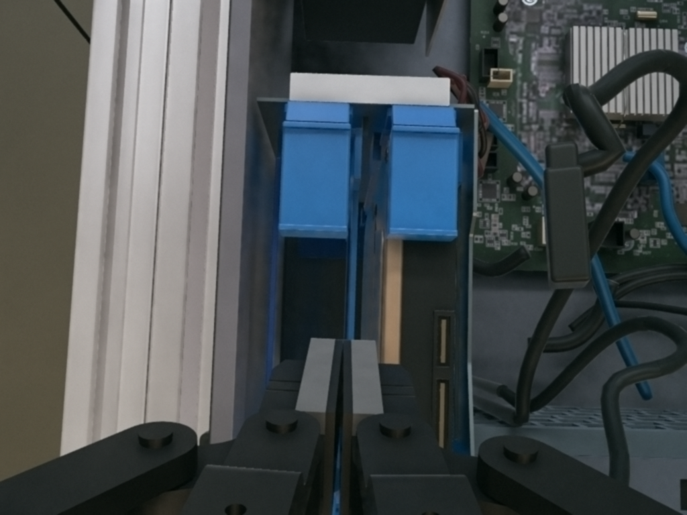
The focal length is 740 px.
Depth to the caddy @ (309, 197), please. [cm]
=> 19.5 centimeters
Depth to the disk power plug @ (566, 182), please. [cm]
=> 14.2 centimeters
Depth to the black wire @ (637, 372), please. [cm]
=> 18.2 centimeters
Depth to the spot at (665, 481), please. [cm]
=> 25.5 centimeters
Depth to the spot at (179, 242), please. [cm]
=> 36.5 centimeters
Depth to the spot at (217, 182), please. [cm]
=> 36.9 centimeters
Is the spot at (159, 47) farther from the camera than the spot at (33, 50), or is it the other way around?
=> the spot at (33, 50)
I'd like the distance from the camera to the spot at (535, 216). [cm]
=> 34.7 centimeters
